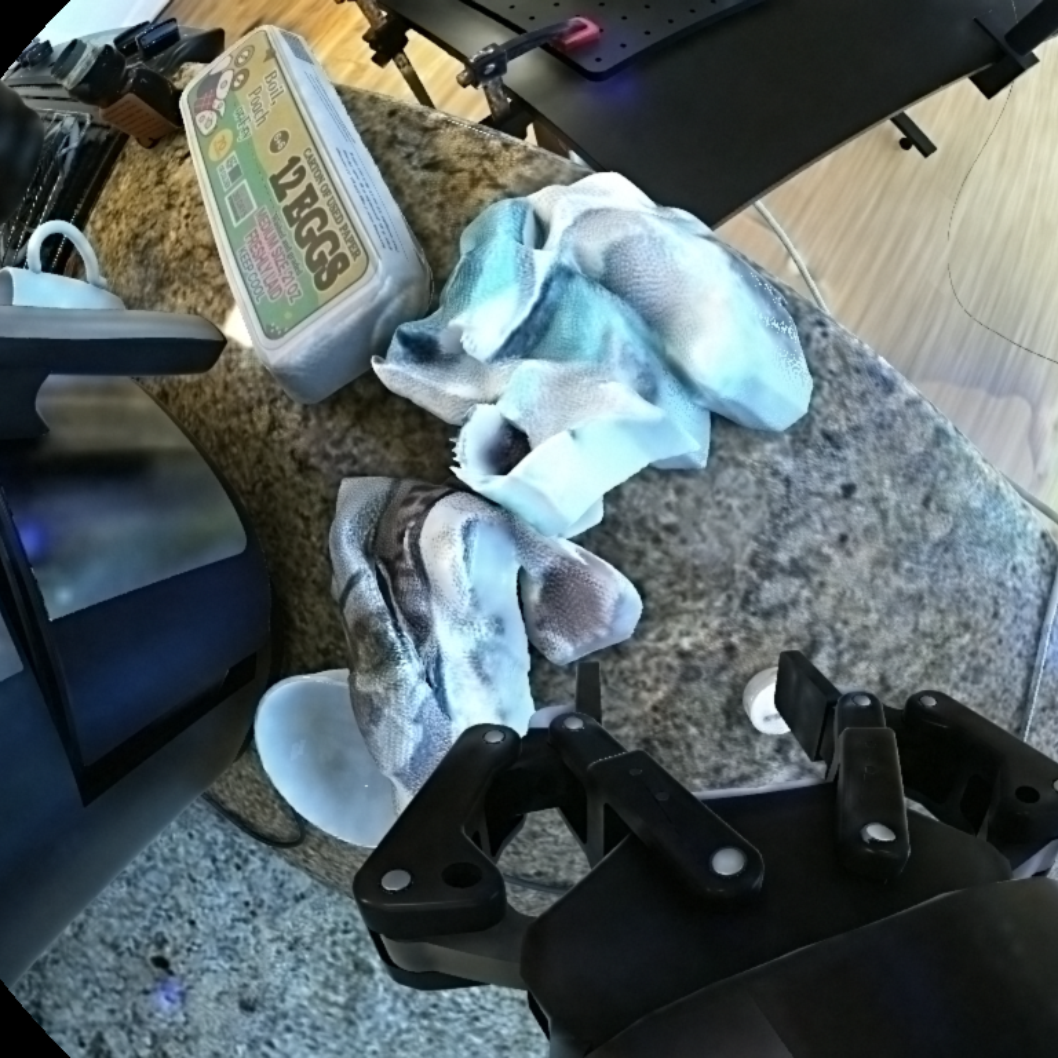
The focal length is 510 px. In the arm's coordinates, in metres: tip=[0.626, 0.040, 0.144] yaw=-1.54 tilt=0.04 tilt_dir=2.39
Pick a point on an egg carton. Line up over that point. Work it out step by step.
Egg carton: at (298, 181)
Going straight down, the gripper lands at: (654, 575)
Error right in the image ≈ -0.186 m
Error up in the image ≈ 0.226 m
Image right, in the arm's axes = (cos(yaw), sin(yaw)) = (cos(-1.54), sin(-1.54)) = (0.031, -1.000)
Image up, in the arm's axes = (-sin(yaw), cos(yaw)) = (1.000, 0.031)
Move = error right · image right + error up · image up = -0.186 · (0.031, -1.000) + 0.226 · (1.000, 0.031) = (0.220, 0.193) m
Goal = tip + move = (0.626, 0.040) + (0.220, 0.193) = (0.846, 0.233) m
Length of the move = √(0.220² + 0.193²) = 0.293 m
Lined up to begin with (within 0.02 m)? 0.293 ≥ 0.02, so no
